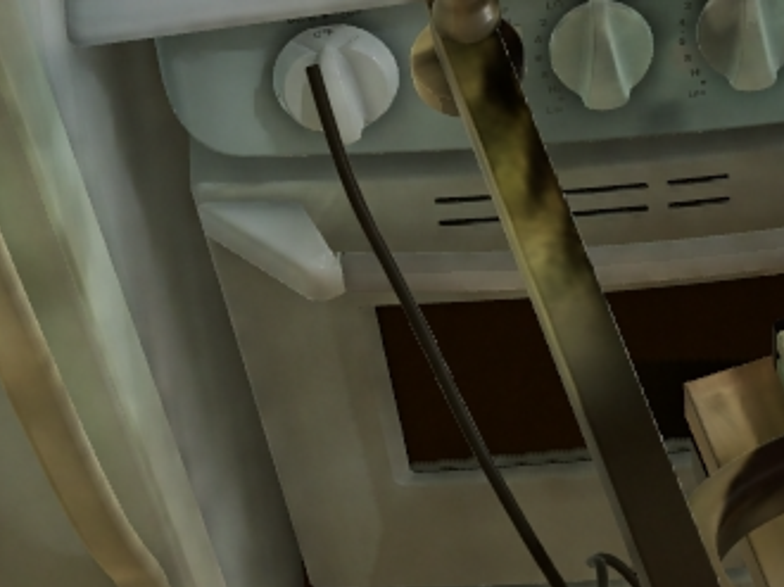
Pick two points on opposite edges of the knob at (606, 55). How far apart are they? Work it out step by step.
Actual size ~ 5.1 cm
Opposite edges: (556, 24), (641, 78)
Apparent size = sqrt((641 - 556)**2 + (78 - 24)**2) = 101 px
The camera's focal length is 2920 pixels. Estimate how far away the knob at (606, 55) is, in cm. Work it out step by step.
Distance = focal length * actual size / apparent size = 2920 * 5.1 / 101 = 147.4 cm
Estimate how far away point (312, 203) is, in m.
1.52
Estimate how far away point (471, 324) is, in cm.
164.6
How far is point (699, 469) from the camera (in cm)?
137.9
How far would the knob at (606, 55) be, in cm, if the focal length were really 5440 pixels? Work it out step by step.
Distance = focal length * actual size / apparent size = 5440 * 5.1 / 101 = 274.7 cm
